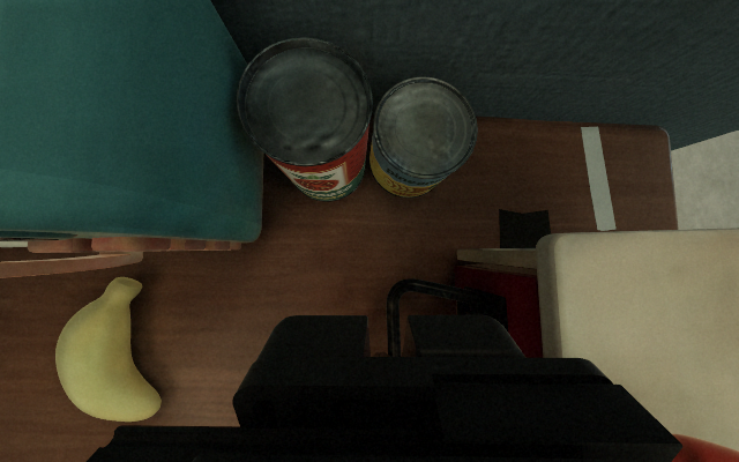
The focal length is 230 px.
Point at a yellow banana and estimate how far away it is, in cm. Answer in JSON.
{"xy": [83, 356], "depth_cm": 14.0}
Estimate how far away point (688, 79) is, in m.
0.154
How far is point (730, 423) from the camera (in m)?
0.083
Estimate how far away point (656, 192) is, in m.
0.200
